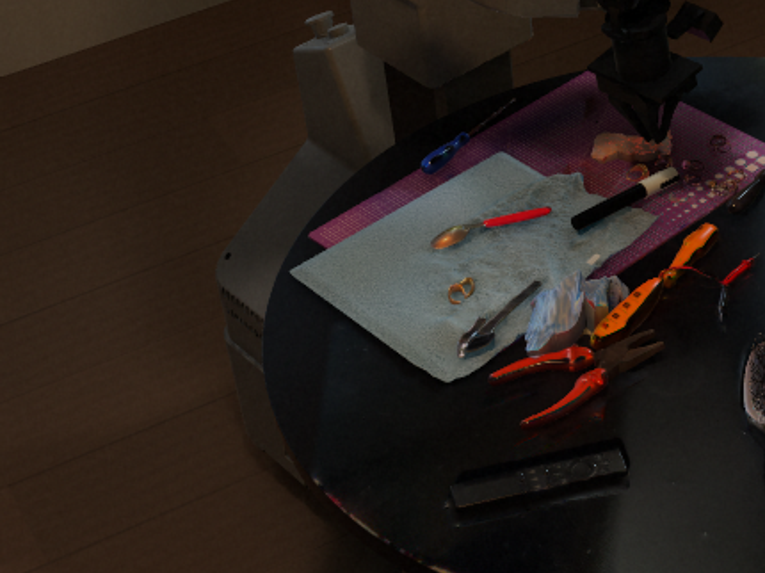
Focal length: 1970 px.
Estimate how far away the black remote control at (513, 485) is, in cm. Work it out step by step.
Real size ≈ 16.1 cm
Endpoints: (453, 499), (624, 462)
Apparent size = √((624 − 453)² + (499 − 462)²) = 175 px
Depth = focal length × real size ÷ apparent size = 1970 × 16.1 ÷ 175 = 181.2 cm
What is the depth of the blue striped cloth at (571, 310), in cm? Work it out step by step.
Real size ≈ 5.9 cm
Endpoints: (557, 284), (584, 334)
Apparent size = √((584 − 557)² + (334 − 284)²) = 57 px
Depth = focal length × real size ÷ apparent size = 1970 × 5.9 ÷ 57 = 203.9 cm
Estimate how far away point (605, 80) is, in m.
2.033
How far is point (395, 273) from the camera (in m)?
2.066
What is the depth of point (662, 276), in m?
2.017
